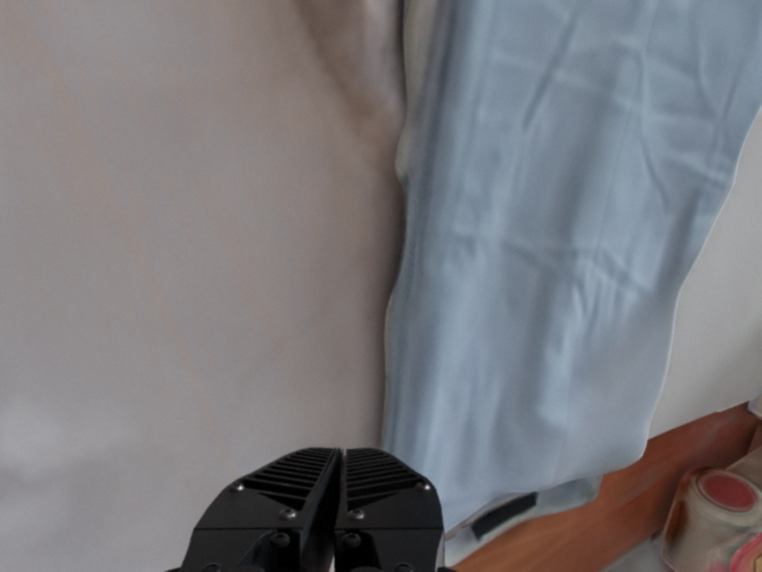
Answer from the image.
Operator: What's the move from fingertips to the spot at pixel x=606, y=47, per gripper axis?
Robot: Go 4.2 in to the right, 6.5 in up and 1.5 in forward.
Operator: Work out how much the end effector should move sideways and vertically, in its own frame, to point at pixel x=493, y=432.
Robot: The sideways and vertical offset from the gripper's axis to pixel x=493, y=432 is 3.0 in to the right and 0.6 in down.
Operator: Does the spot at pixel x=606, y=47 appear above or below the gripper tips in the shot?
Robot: In the shot, the spot at pixel x=606, y=47 is above the gripper tips.
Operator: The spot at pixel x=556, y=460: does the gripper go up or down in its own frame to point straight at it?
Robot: In the gripper's frame, pointing straight at the spot at pixel x=556, y=460 requires the gripper to move down.
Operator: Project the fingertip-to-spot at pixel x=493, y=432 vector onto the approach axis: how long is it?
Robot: 4.7 in.
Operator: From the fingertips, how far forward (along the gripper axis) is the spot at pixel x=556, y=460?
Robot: 5.7 in in the pointing direction.
